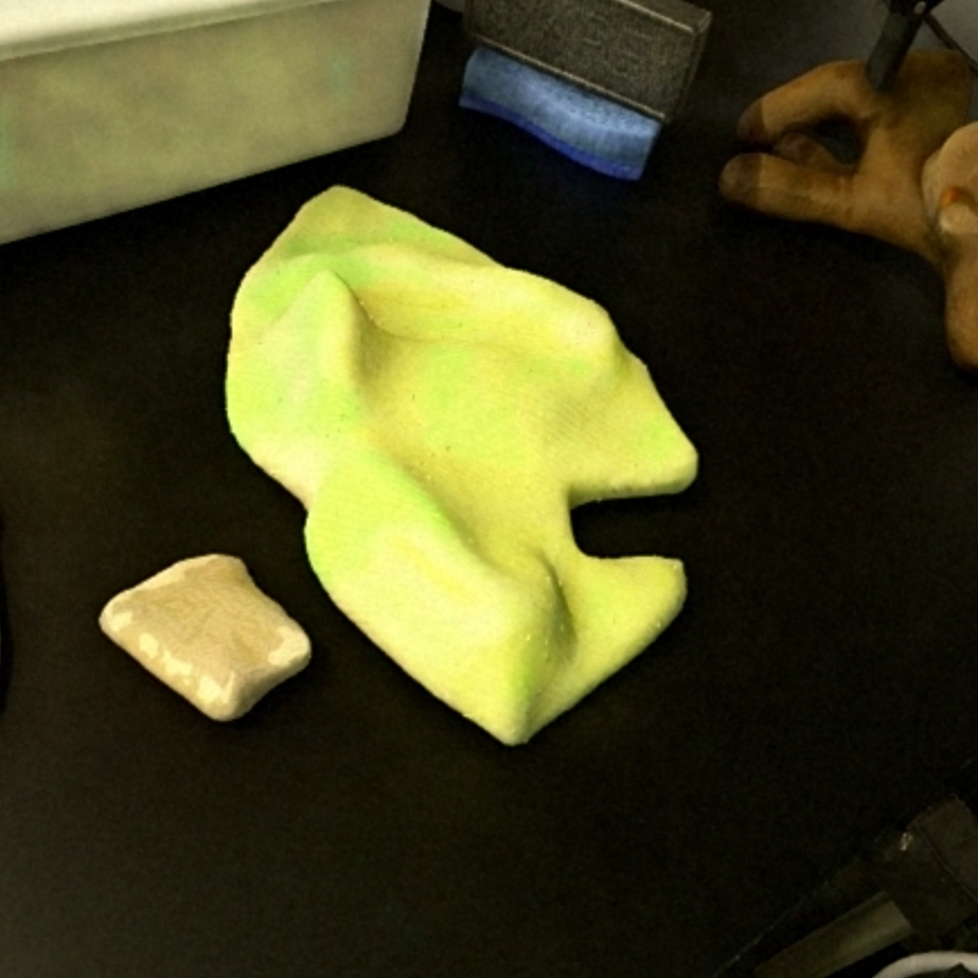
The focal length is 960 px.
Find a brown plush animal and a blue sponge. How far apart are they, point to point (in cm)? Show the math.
Brown plush animal: at (972, 235), depth ≈ 47.9 cm
Blue sponge: at (566, 111), depth ≈ 51.8 cm
Offset across the image ≈ 21.9 cm
Depth offset = 51.8 - 47.9 = 3.9 cm
Straight-line distance = sqrt(offset across the image^2 + depth offset^2) = sqrt(21.9^2 + 3.9^2) = 22.2 cm
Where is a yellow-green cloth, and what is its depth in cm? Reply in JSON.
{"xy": [517, 424], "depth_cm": 37.3}
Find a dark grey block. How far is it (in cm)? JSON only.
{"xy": [530, 5], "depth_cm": 50.1}
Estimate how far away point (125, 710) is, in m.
0.307
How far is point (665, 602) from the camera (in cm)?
36.0
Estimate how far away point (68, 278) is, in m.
0.398
